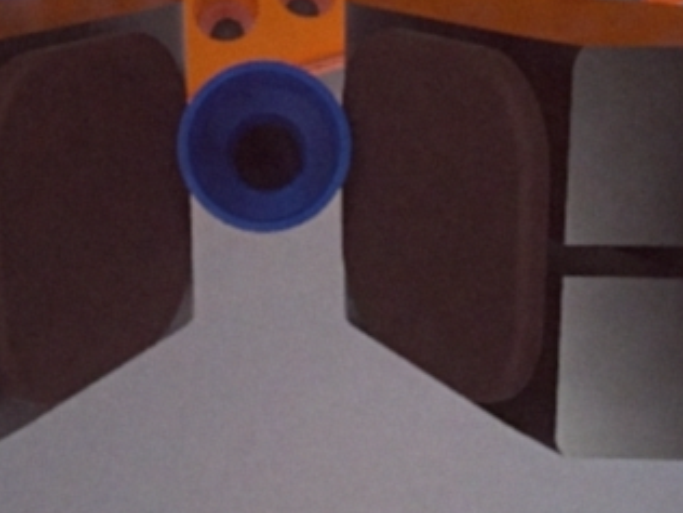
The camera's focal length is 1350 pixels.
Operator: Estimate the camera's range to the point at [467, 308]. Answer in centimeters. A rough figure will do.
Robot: I'd estimate 11 centimeters.
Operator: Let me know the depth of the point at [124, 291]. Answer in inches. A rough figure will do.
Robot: That's 5 inches.
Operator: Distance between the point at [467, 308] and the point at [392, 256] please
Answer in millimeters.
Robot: I'd say 13 millimeters.
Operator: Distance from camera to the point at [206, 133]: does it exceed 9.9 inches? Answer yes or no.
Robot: no
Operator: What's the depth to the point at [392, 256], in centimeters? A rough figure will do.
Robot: It's roughly 12 centimeters from the lens.
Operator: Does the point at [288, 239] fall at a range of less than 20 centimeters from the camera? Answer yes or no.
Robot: no
